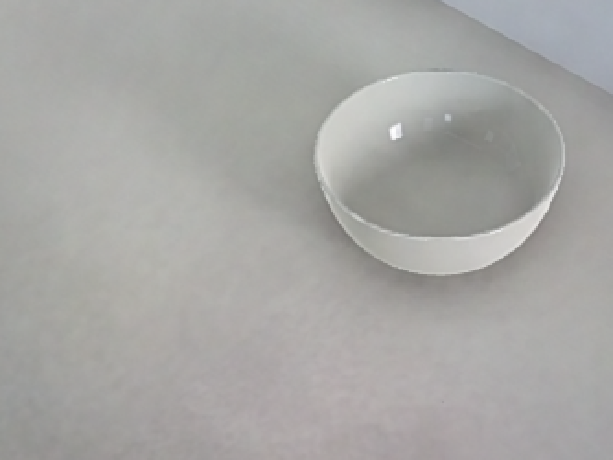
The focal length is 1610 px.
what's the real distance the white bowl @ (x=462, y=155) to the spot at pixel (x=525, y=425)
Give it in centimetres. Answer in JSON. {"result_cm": 16.4}
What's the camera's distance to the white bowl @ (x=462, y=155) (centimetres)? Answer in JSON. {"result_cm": 83.4}
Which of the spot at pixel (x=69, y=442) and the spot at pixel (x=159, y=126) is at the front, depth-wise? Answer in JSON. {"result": "spot at pixel (x=69, y=442)"}
